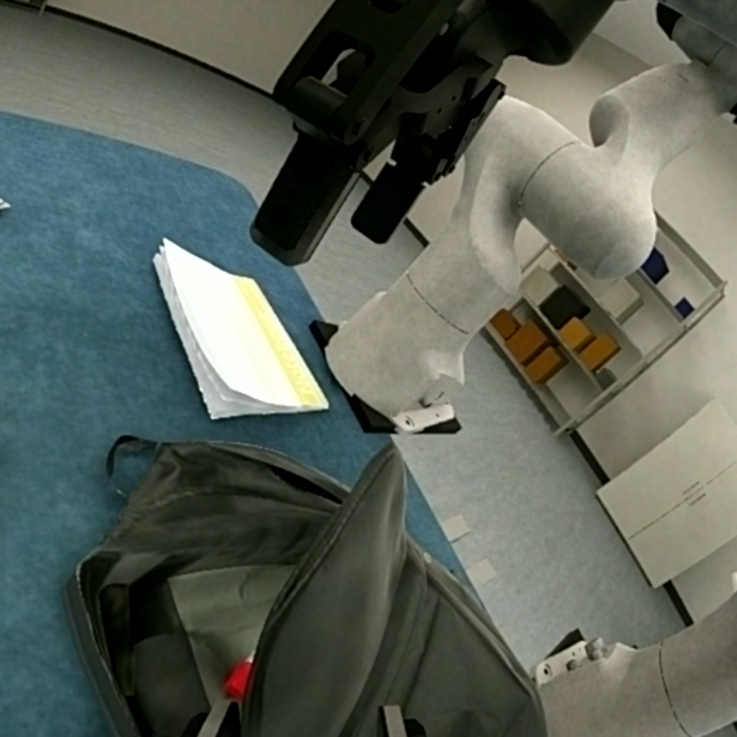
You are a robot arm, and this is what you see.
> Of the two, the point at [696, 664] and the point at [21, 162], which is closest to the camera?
the point at [696, 664]
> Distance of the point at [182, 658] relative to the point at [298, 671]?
15.2 cm
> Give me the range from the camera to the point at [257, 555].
31.3 cm
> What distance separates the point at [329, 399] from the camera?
54.2 cm
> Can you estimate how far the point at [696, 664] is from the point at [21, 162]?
89.6 cm
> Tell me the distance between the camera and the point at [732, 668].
25.8 cm
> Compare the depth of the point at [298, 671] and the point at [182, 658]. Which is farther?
the point at [182, 658]
